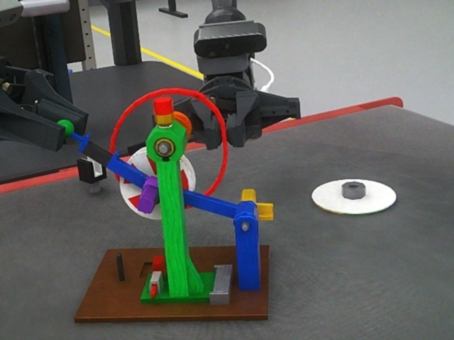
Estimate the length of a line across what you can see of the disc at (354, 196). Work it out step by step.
True span ~ 10.3 cm
Opposite edges: (312, 196), (395, 196)
Apparent span = 395 - 312 = 83 px
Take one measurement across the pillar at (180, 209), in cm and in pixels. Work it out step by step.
True span ~ 16.8 cm
Opposite edges: (177, 303), (183, 126)
Apparent span = sqrt((183 - 177)**2 + (303 - 126)**2) = 177 px
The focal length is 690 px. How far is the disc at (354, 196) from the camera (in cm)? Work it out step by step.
Depth = focal length * true span / apparent span = 690 * 10.3 / 83 = 85.6 cm
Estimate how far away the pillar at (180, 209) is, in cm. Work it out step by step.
Depth = focal length * true span / apparent span = 690 * 16.8 / 177 = 65.5 cm
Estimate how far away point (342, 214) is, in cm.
82.1
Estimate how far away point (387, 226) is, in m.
0.786
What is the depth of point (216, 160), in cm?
101.9
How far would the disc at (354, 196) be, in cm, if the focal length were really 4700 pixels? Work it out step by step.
Depth = focal length * true span / apparent span = 4700 * 10.3 / 83 = 583.3 cm
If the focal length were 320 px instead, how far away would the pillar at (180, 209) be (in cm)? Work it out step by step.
Depth = focal length * true span / apparent span = 320 * 16.8 / 177 = 30.4 cm
